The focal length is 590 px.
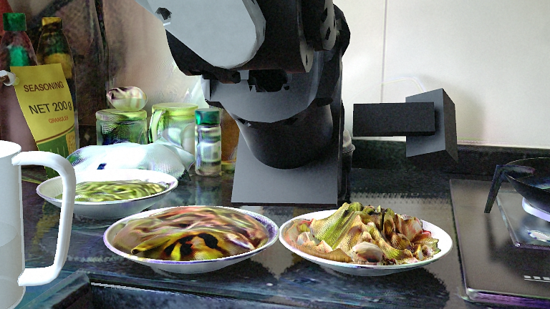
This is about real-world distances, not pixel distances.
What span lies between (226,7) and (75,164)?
2.461 ft

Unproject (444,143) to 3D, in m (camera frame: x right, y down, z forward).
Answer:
(0.098, -0.006, 0.343)

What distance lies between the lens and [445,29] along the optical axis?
97.2 centimetres

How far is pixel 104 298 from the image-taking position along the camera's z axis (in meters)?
0.541

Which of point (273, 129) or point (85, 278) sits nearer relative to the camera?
point (273, 129)

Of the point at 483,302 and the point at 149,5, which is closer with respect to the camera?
the point at 149,5

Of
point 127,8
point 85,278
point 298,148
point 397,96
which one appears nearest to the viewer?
point 298,148

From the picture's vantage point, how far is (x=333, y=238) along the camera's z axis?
0.610 meters

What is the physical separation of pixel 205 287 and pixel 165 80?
2.116 ft

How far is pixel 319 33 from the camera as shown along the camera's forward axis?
0.854 ft

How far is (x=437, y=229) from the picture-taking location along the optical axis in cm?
62.2

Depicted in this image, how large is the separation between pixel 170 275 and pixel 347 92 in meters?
0.565

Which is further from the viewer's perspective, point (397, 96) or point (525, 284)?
point (397, 96)

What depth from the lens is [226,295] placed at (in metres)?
0.517

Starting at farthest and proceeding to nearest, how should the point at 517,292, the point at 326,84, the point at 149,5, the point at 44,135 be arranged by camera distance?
1. the point at 44,135
2. the point at 517,292
3. the point at 326,84
4. the point at 149,5

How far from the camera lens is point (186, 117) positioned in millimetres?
1005

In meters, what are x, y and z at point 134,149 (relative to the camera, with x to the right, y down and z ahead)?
(-0.214, -0.007, 0.898)

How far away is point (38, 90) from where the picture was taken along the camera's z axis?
3.102 ft

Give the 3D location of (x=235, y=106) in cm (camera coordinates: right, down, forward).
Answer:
(-2.1, -2.6, 31.7)

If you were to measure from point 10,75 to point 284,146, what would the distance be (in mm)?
690

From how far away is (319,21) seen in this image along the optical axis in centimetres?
25.5

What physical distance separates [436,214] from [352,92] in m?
0.330

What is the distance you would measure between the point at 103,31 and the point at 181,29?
0.935 m
